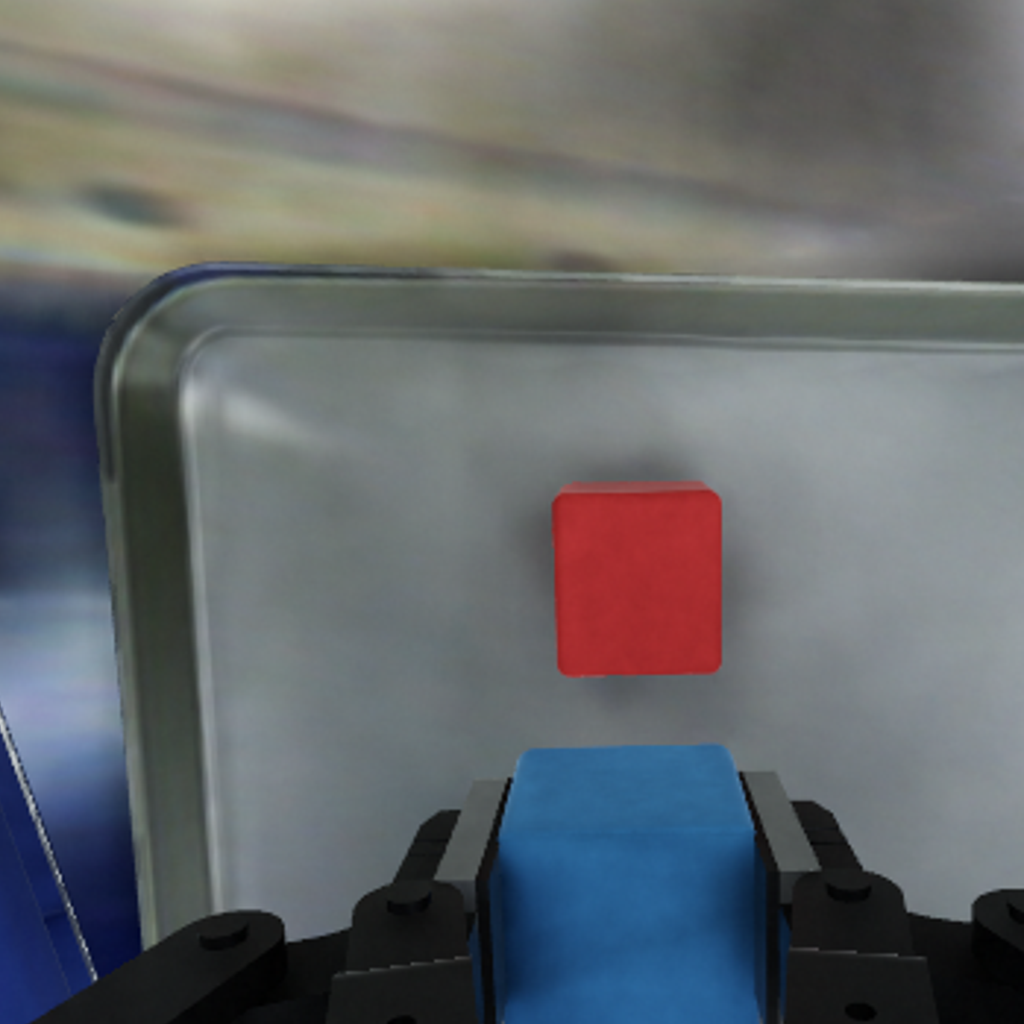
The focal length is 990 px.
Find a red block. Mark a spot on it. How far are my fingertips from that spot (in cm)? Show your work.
Where the fingertips would meet: pixel (627, 851), depth ≈ 14.9 cm
Red block: pixel (626, 576), depth ≈ 20.9 cm
Ahead = object depth - fingertip depth = 20.9 - 14.9 = 6.0 cm
Right of the fingertips ≈ 0.0 cm
Down from the fingertips ≈ -4.3 cm
Straight-line distance = √(ahead² + right² + down²) = √(6.0² + 0.0² + (-4.3)²) = 7.4 cm
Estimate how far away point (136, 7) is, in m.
0.22
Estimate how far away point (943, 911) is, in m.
0.27
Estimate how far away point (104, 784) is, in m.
0.26
